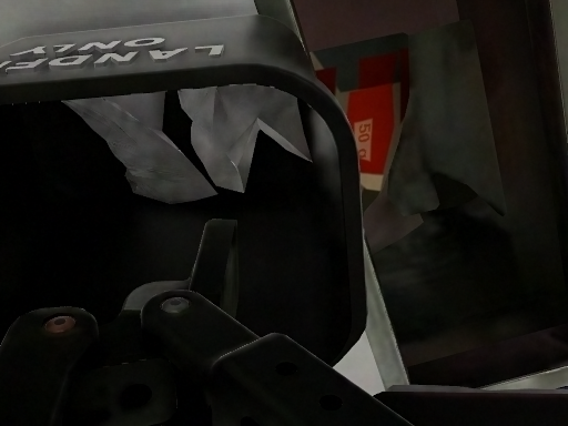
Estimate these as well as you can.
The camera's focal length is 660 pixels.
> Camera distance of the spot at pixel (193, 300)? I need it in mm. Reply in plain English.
113 mm, roughly.
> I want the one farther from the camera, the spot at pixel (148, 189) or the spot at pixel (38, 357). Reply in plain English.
I'd go with the spot at pixel (148, 189).
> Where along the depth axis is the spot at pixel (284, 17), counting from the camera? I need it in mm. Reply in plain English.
Estimated at 347 mm.
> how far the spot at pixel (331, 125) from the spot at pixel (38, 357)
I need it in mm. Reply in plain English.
Just about 124 mm.
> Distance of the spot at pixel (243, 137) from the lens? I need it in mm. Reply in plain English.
It's roughly 338 mm from the lens.
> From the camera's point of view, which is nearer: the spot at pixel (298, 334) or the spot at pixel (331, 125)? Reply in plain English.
The spot at pixel (331, 125).
